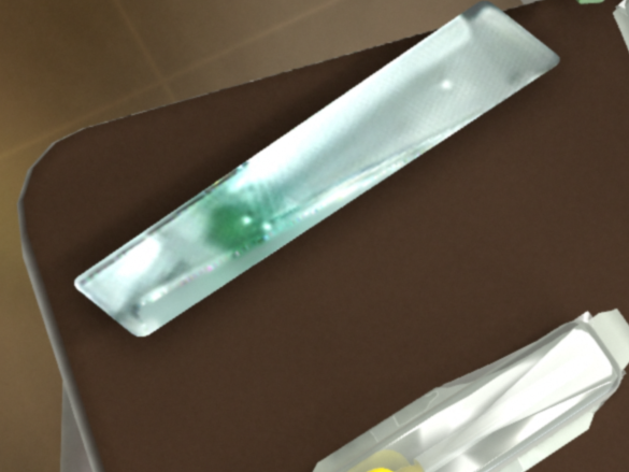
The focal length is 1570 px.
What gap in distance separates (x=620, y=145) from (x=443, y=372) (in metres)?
0.09

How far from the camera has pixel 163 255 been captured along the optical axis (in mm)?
393

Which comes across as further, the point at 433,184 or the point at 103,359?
the point at 433,184

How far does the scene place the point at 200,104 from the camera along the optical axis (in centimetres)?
43.3

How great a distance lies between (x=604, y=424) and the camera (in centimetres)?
42.1

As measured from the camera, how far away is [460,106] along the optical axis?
0.42m

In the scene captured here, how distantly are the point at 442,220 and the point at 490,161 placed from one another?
0.91 inches

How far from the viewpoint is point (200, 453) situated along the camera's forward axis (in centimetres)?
40.3

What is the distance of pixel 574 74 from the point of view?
452 mm

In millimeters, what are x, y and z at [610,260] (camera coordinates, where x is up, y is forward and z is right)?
(-7, 436, 82)

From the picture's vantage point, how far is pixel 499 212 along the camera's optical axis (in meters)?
0.43

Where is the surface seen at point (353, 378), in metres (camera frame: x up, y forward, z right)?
(-0.038, 0.415, 0.010)

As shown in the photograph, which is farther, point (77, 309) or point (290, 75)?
point (290, 75)

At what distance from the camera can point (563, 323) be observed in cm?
42.8

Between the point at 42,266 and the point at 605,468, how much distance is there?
6.22 inches

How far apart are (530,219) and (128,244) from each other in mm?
115
